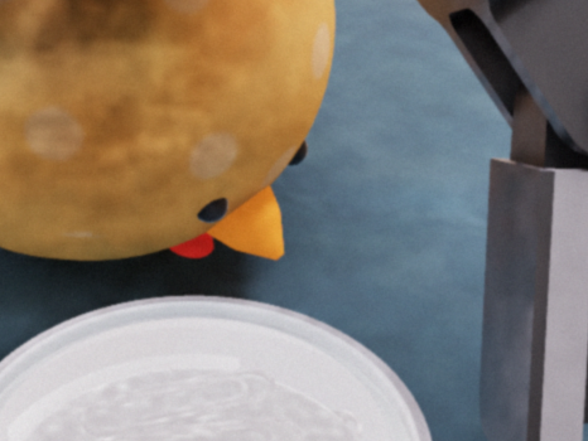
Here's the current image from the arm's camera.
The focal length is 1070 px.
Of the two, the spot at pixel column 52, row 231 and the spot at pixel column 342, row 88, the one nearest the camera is the spot at pixel column 52, row 231.
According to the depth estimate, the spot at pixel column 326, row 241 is 0.240 m from the camera.
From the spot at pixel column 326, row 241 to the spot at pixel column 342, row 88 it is 0.081 m.
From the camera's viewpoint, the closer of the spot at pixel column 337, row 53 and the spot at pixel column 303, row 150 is the spot at pixel column 303, row 150.
